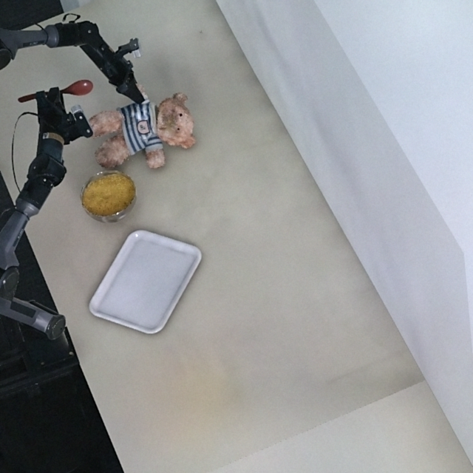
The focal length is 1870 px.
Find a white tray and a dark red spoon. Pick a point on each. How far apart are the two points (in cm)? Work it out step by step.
White tray: at (132, 282), depth ≈ 451.0 cm
Dark red spoon: at (79, 87), depth ≈ 417.9 cm
Difference across the image ≈ 45.4 cm
Depth difference = 451.0 − 417.9 = 33.1 cm
Straight-line distance = √(difference across the image² + depth difference²) = √(45.4² + 33.1²) = 56.2 cm
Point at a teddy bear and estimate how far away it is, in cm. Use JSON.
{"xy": [151, 123], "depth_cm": 467.9}
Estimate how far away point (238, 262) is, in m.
4.503
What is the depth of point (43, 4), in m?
6.126
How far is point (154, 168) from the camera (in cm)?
469.2
